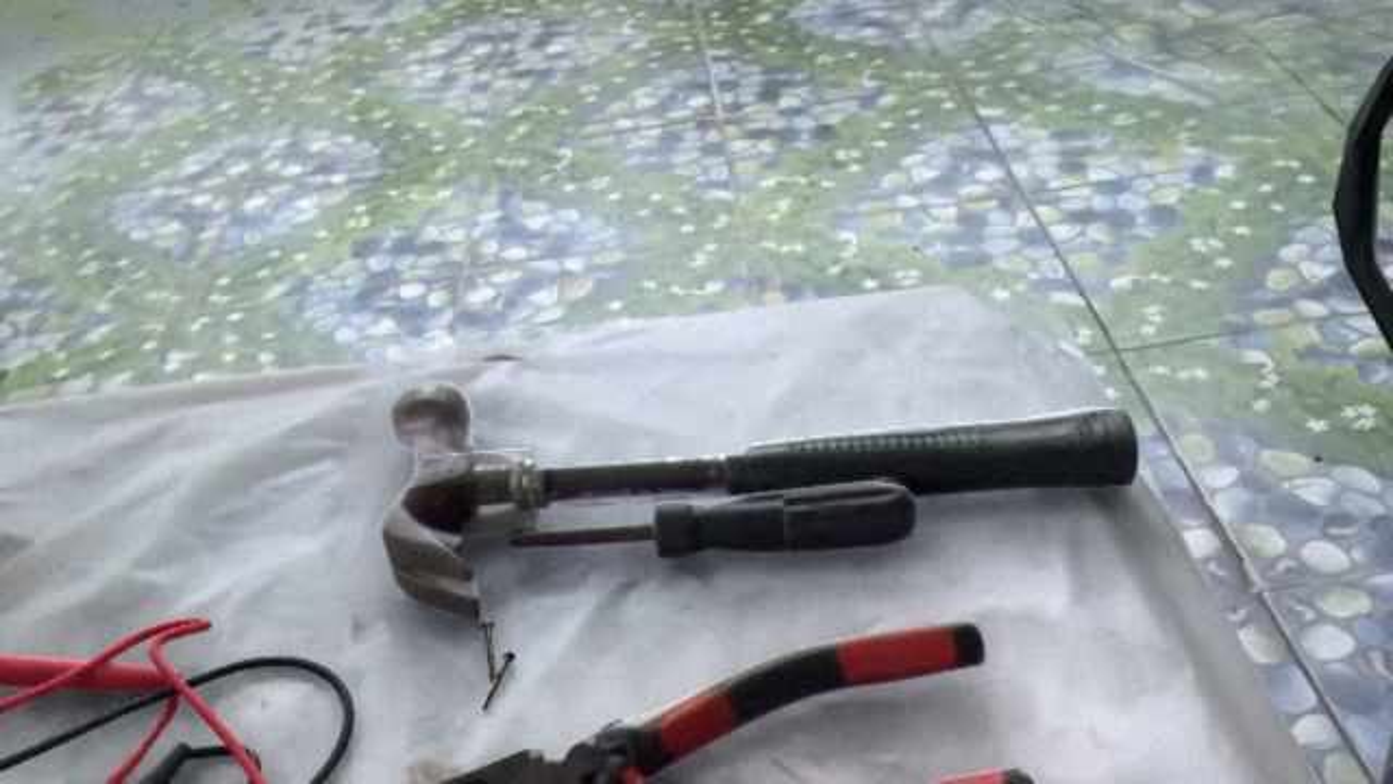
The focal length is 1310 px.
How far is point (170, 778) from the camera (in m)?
0.386
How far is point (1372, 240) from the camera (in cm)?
26.9
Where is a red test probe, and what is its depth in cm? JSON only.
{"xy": [112, 671], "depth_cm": 41.8}
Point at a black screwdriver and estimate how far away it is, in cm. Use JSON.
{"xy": [795, 515], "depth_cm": 43.6}
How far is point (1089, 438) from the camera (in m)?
0.447
